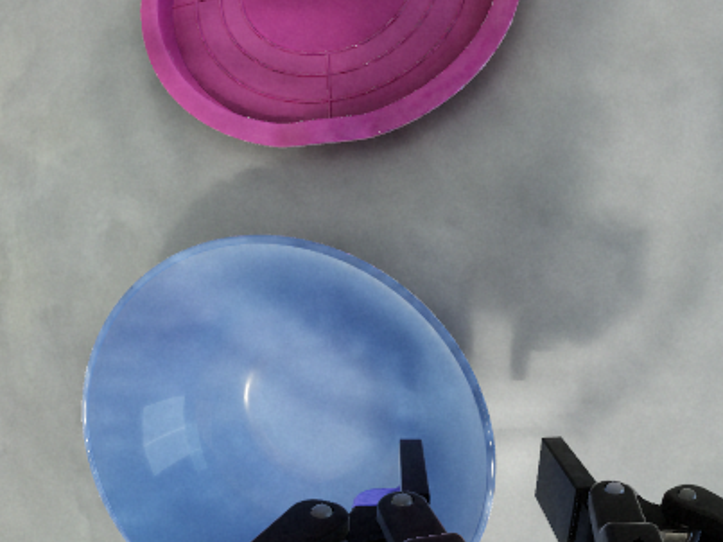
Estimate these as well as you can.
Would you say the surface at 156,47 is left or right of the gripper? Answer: left
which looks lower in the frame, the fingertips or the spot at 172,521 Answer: the spot at 172,521
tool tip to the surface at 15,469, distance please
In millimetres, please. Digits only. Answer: 299
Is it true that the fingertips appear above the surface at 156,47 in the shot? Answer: no
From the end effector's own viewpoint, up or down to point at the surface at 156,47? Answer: up
